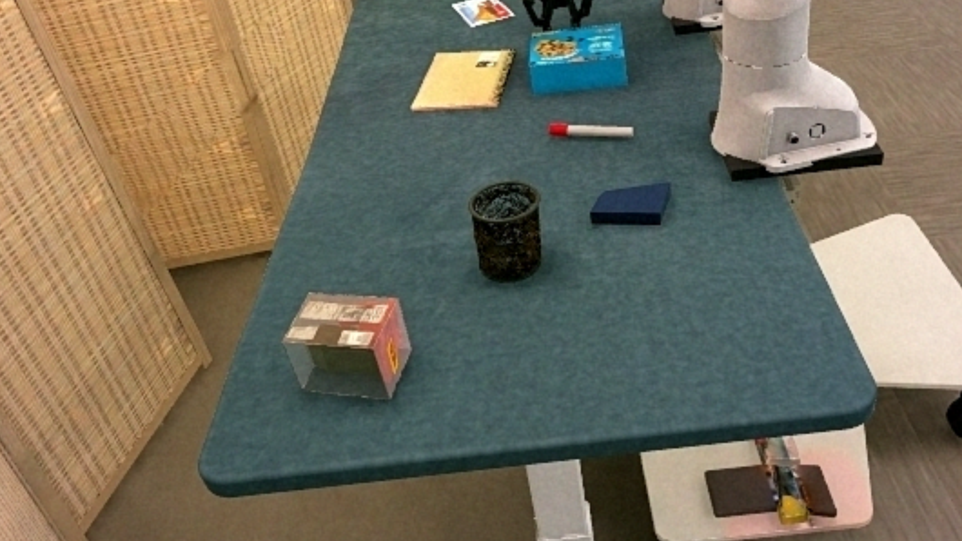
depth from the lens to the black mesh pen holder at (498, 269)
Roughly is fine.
1.1 metres.
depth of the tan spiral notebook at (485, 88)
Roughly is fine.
1.6 metres.
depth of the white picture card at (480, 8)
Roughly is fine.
1.9 metres.
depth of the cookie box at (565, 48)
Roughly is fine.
1.5 metres.
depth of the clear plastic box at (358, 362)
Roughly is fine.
1.0 metres.
